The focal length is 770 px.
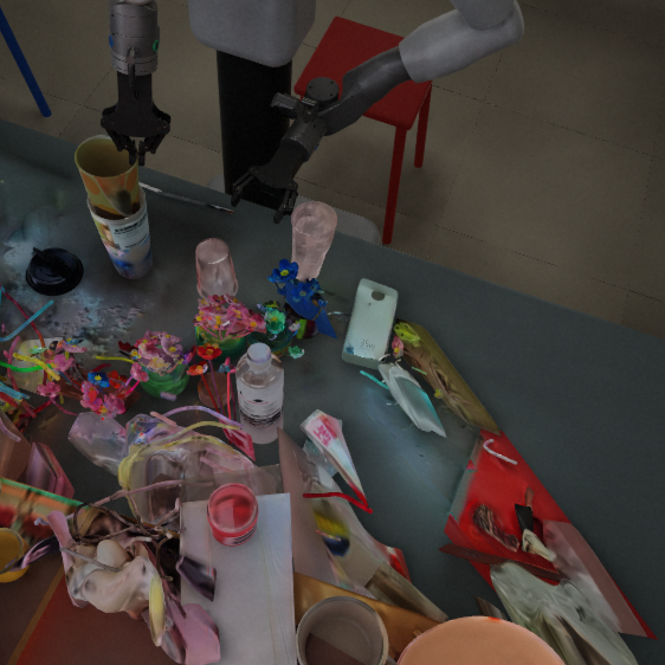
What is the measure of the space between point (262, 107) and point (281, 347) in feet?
1.48

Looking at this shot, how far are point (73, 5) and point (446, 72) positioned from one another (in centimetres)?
196.2

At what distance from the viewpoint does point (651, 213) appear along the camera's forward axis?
8.119 ft

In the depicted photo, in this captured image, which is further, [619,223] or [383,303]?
[619,223]

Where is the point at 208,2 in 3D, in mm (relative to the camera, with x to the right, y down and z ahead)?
(-187, -498, 1173)

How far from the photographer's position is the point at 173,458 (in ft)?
3.31

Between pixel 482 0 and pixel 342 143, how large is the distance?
138.2cm

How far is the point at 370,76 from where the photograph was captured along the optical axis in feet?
4.28

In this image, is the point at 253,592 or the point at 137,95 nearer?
the point at 253,592

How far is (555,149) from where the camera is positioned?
2.58 metres

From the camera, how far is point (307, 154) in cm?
132.2

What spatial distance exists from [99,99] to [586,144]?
1619mm

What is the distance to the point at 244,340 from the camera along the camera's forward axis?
1.18 metres

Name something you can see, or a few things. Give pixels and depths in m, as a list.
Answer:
- pale pink cup (311,256): 1.212 m
- clear water bottle (265,391): 0.988 m
- paper cup (117,189): 1.074 m

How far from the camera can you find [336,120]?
4.410ft

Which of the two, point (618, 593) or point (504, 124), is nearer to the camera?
point (618, 593)

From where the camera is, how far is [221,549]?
2.935 feet

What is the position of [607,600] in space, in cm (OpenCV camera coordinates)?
(35.6, 34.7, 98.7)
